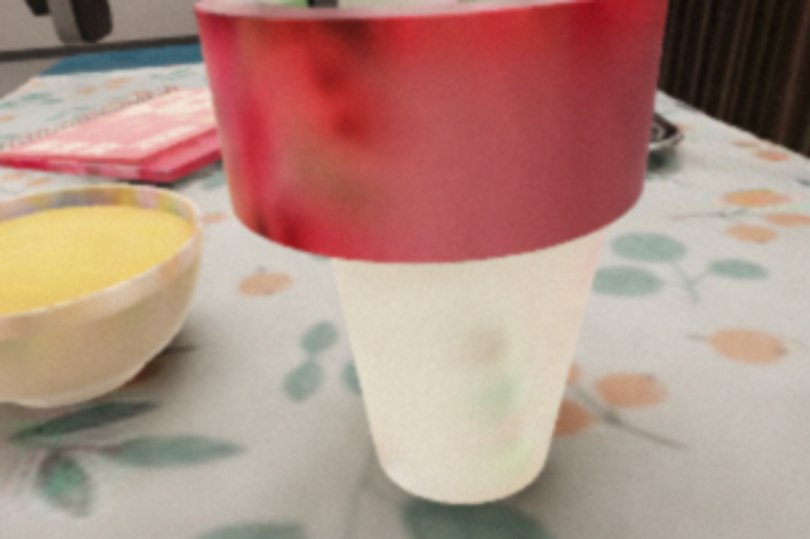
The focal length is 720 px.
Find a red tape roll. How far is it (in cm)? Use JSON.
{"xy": [478, 95], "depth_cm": 12.8}
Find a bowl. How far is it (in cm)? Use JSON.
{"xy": [108, 331], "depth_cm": 22.3}
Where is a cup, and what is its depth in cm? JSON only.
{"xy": [451, 379], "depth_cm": 17.3}
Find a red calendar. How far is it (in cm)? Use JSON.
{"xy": [175, 132], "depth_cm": 51.2}
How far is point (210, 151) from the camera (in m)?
0.477
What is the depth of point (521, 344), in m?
0.168
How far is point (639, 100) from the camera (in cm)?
14.7
